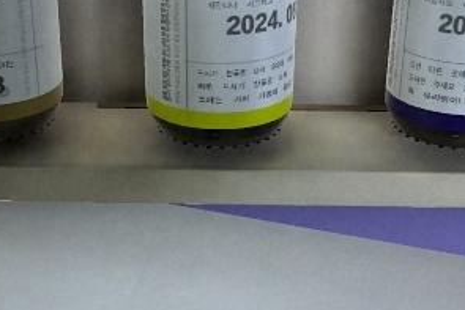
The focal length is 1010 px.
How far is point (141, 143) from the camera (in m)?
0.168
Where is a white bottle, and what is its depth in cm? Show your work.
Position in the image: (234, 14)
Endpoints: (143, 46), (294, 46)
Apparent span = 294 - 143 = 151 px
True span: about 2.4 cm
Depth = focal length * true span / apparent span = 1010 * 2.4 / 151 = 16.1 cm
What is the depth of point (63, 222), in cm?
19.7
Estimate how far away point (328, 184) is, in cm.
16.1
